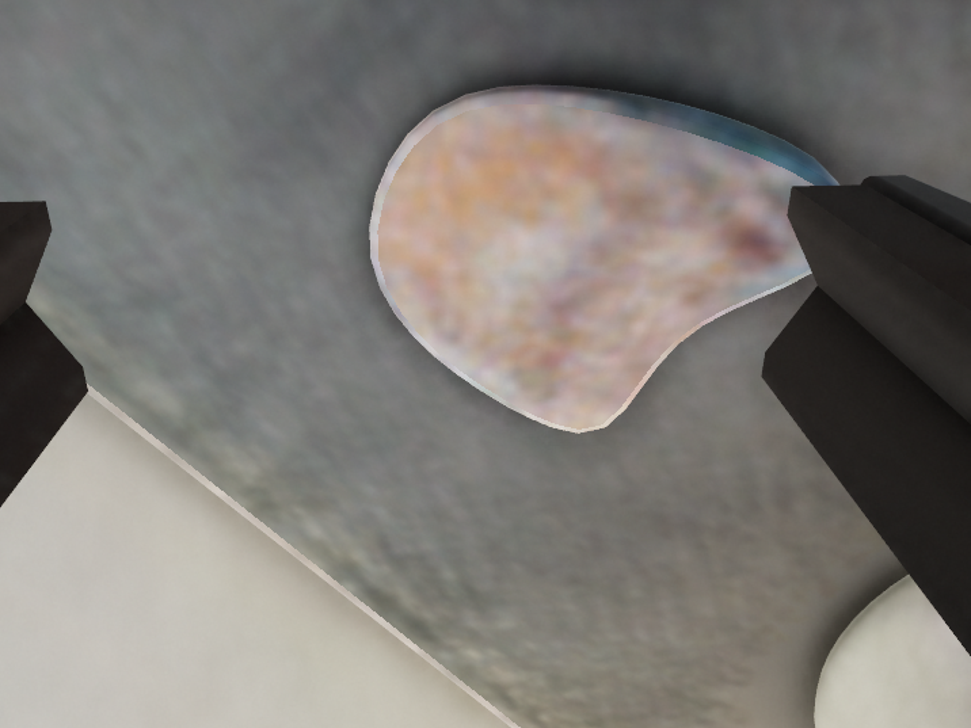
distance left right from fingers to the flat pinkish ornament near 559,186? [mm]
19mm right, more or less.

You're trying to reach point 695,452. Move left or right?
Right for point 695,452.

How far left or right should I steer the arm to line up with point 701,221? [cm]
That's 3.8cm right.

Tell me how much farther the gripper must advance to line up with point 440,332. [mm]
Approximately 26mm.

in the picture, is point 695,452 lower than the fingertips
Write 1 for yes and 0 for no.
1.

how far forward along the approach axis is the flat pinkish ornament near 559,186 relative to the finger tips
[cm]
The flat pinkish ornament near 559,186 is 2.0cm ahead.

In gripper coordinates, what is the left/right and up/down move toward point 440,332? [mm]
Go 2mm right and 21mm down.

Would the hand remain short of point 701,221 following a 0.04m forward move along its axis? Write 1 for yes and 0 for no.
0

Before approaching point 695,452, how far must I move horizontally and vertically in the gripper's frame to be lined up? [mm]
You'd move 46mm right and 46mm down.

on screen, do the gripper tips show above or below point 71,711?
In the image, the gripper tips are above point 71,711.

